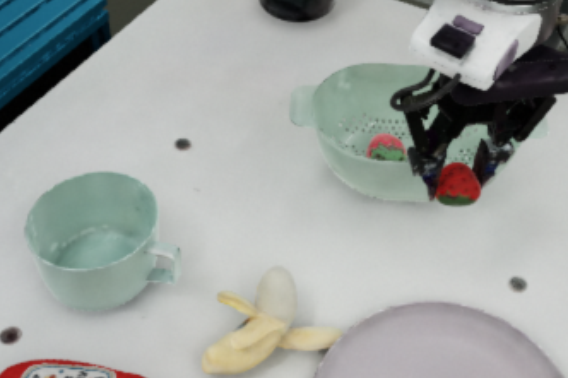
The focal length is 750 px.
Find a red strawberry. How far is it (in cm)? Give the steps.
Pixel: (466, 187)
Edge pixels: (457, 162), (457, 206)
Size in the image = 206 - 162 = 44 px
Real size: about 4.2 cm
Depth = focal length * real size / size in the image = 750 * 4.2 / 44 = 71.6 cm
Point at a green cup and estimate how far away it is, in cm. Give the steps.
Pixel: (79, 252)
Edge pixels: (75, 176), (125, 302)
Size in the image = sqrt((125 - 75)^2 + (302 - 176)^2) = 136 px
Real size: about 14.2 cm
Depth = focal length * real size / size in the image = 750 * 14.2 / 136 = 78.3 cm
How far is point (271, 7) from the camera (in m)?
1.16
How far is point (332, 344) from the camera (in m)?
0.77
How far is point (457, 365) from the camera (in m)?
0.77
